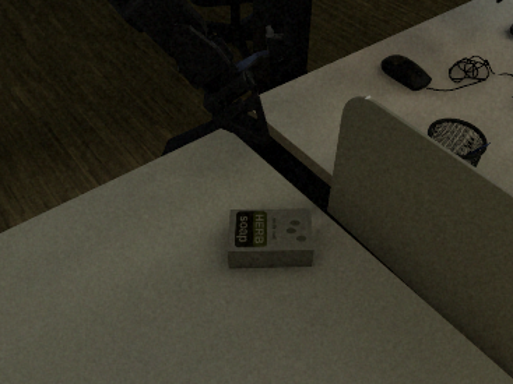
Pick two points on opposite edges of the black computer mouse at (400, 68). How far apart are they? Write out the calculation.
Actual span ≈ 10.6 cm
Endpoints: (383, 58), (428, 85)
Span in pixels = √((428 − 383)² + (85 − 58)²) = 52 px
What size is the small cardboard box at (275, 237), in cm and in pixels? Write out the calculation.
Actual span ≈ 11.6 cm
Endpoints: (228, 239), (312, 237)
Span in pixels = √((312 − 228)² + (239 − 237)²) = 84 px
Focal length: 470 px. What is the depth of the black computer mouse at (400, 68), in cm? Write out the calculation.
Depth = focal length × actual span / span in pixels = 470 × 10.6 / 52 = 95.8 cm
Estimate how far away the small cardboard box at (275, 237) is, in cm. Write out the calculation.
Depth = focal length × actual span / span in pixels = 470 × 11.6 / 84 = 64.9 cm
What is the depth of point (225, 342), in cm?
57.0
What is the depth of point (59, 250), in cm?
64.4
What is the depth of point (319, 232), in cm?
70.4
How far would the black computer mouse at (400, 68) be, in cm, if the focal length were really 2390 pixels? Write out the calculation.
Depth = focal length × actual span / span in pixels = 2390 × 10.6 / 52 = 487.2 cm
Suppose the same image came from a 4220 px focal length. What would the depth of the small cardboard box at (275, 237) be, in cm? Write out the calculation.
Depth = focal length × actual span / span in pixels = 4220 × 11.6 / 84 = 582.8 cm
